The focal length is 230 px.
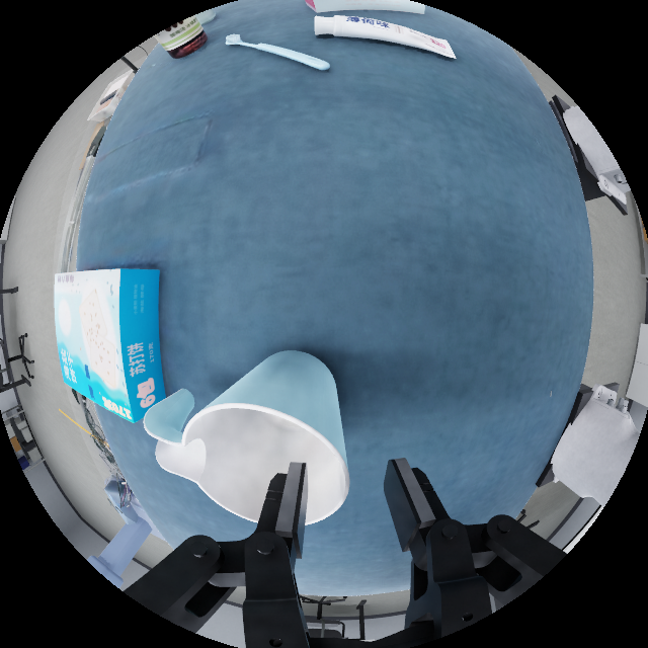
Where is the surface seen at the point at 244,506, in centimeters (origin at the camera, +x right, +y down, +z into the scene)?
(-4.5, 10.2, 9.6)

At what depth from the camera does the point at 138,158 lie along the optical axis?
15.7 centimetres

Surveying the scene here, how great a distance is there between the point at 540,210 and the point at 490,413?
0.737 feet

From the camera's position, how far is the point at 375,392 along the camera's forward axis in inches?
7.12

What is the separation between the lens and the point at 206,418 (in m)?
0.100

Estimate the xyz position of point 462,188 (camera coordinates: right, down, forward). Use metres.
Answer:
(0.121, -0.118, 0.153)

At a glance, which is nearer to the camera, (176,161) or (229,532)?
(176,161)

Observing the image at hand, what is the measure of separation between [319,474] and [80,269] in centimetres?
36.7

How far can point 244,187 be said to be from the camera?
16.2cm

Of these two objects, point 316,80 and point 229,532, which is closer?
point 316,80

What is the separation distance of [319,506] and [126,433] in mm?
297

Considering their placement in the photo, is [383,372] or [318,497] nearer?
[318,497]

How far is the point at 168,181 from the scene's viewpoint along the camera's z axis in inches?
6.36

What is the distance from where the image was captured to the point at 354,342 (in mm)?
176

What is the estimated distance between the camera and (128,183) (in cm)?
16.2

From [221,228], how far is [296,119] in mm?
122

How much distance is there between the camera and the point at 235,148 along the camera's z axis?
0.511 feet
